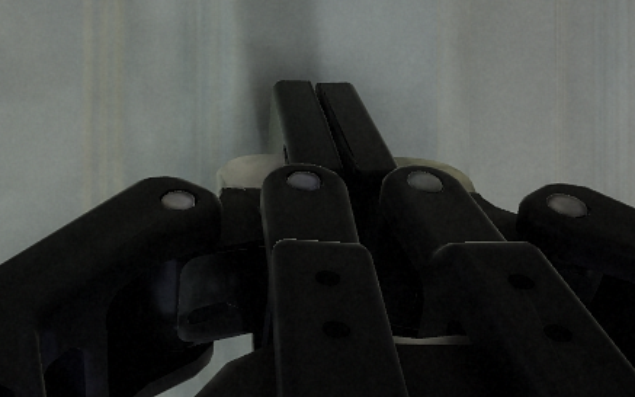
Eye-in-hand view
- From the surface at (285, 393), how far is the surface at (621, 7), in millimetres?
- The distance is about 231 mm.
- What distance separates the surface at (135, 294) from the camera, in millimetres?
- About 131 mm from the camera.
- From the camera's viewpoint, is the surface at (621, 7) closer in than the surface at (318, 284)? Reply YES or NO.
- NO.
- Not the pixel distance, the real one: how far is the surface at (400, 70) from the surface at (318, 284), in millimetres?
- Roughly 98 mm.
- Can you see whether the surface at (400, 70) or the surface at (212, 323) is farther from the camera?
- That would be the surface at (400, 70).
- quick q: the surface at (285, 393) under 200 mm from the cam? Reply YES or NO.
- YES.
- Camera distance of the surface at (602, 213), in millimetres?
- 130 mm, roughly.
